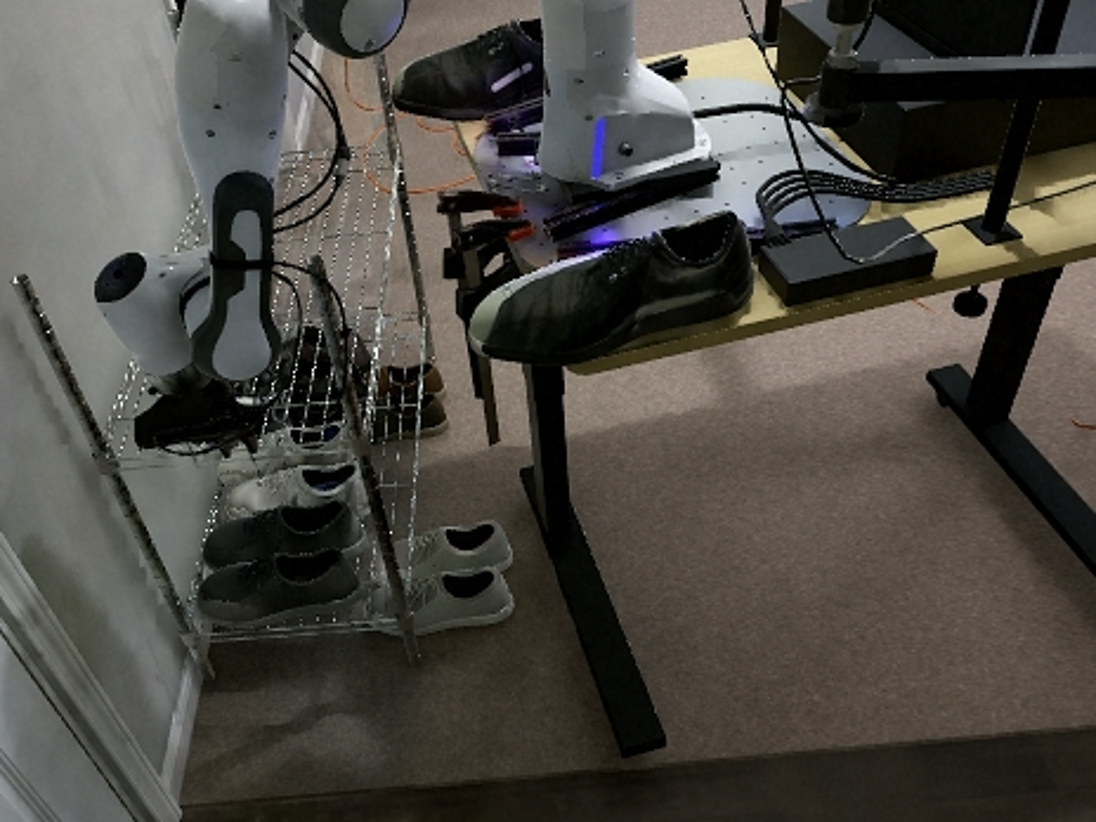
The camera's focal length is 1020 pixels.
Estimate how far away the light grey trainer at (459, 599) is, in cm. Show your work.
Physical span ≈ 10.3 cm
Endpoints: (455, 571), (464, 625)
Apparent span = √((464 − 455)² + (625 − 571)²) = 55 px
Depth = focal length × physical span / apparent span = 1020 × 10.3 / 55 = 191.0 cm
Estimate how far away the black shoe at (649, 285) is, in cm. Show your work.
Physical span ≈ 31.9 cm
Endpoints: (470, 345), (750, 253)
Apparent span = √((750 − 470)² + (345 − 253)²) = 295 px
Depth = focal length × physical span / apparent span = 1020 × 31.9 / 295 = 110.3 cm
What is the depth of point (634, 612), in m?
1.928
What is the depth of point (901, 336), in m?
2.453
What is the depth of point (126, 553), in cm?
162.7
